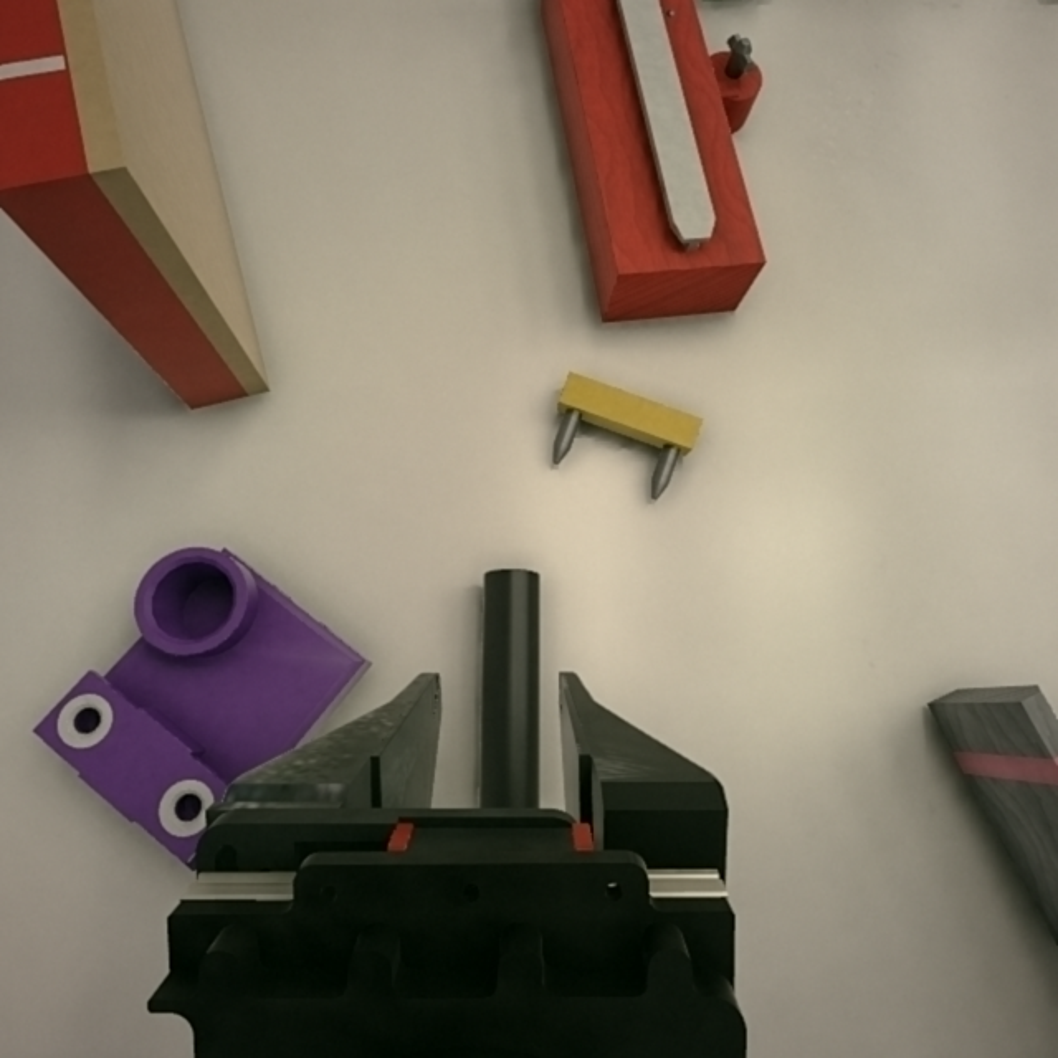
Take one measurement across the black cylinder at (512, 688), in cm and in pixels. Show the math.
True size ≈ 1.9 cm
Edges: (481, 688), (540, 688)
Size in the image = 540 - 481 = 59 px
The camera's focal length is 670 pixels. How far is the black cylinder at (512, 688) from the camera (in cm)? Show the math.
Distance = focal length · true size / size in the image = 670 · 1.9 / 59 = 21.6 cm
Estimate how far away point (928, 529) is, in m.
0.262
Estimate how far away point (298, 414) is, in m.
0.256
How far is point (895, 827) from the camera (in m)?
0.231
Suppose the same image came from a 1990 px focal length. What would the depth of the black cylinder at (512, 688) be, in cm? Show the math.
Distance = focal length · true size / size in the image = 1990 · 1.9 / 59 = 64.1 cm
